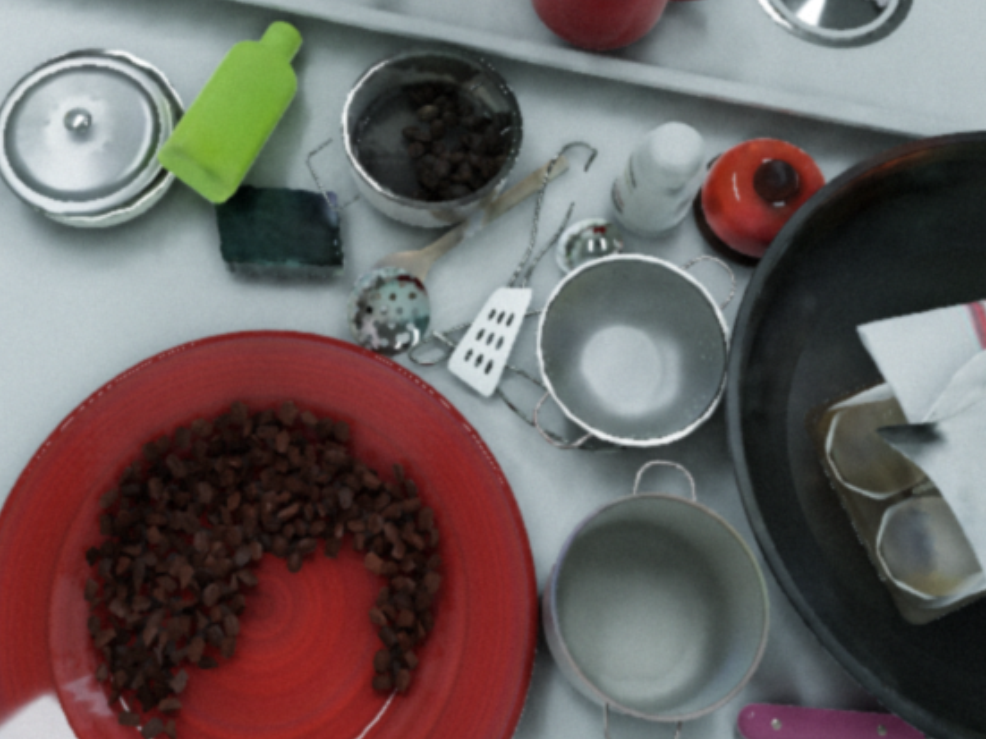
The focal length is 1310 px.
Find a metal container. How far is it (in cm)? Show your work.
Pixel: (629, 573)
Edges: (576, 528), (729, 700)
Size in the image = sqrt((729 - 576)^2 + (700 - 528)^2) = 230 px
Actual size: about 10.6 cm
Depth = focal length * actual size / size in the image = 1310 * 10.6 / 230 = 60.4 cm
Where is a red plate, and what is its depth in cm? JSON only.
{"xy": [283, 680], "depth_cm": 61.3}
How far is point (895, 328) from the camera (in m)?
0.606
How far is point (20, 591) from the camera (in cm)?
60.7
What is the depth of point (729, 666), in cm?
59.5
